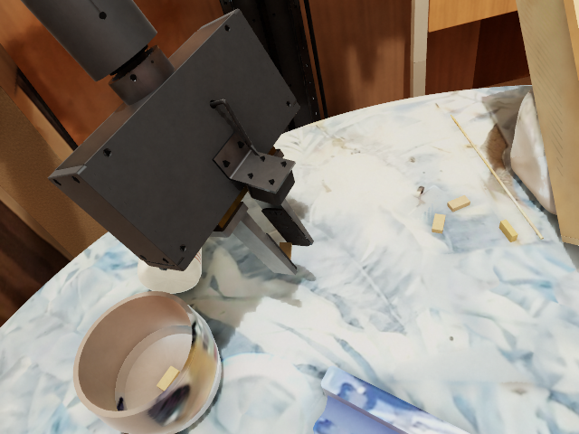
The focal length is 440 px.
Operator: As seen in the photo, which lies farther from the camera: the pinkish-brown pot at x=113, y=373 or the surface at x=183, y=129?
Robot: the pinkish-brown pot at x=113, y=373
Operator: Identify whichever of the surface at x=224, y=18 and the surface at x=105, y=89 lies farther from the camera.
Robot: the surface at x=105, y=89
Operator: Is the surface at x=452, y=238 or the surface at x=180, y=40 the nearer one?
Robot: the surface at x=452, y=238
